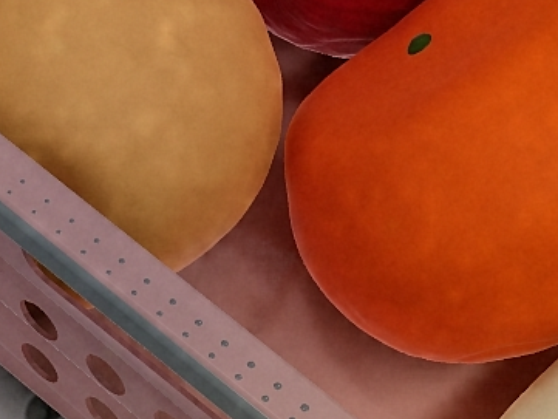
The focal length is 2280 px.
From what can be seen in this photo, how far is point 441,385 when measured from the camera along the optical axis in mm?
460

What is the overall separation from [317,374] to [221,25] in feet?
0.255

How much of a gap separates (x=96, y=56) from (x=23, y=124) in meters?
0.018

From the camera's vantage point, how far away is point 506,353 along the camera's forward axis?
0.433m

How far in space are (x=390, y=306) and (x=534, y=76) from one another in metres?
0.051

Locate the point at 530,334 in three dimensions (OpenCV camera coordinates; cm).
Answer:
(4.7, 2.3, 42.5)

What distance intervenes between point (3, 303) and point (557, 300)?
0.338 feet

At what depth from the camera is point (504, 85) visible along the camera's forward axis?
0.407 meters

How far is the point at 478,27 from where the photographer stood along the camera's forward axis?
1.402 feet

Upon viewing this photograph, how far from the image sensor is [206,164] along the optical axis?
41.8 centimetres

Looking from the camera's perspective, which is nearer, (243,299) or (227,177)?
(227,177)

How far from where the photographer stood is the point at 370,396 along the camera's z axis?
0.457m

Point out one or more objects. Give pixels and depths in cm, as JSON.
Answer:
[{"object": "orange fruit", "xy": [492, 98], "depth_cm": 40.6}]

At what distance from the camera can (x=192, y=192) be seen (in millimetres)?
417

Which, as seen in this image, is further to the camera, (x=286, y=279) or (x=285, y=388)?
(x=286, y=279)

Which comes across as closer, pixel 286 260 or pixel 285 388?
pixel 285 388

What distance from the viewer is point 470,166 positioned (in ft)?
1.333

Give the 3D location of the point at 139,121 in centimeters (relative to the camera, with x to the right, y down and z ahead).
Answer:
(-2.5, -1.6, 41.0)
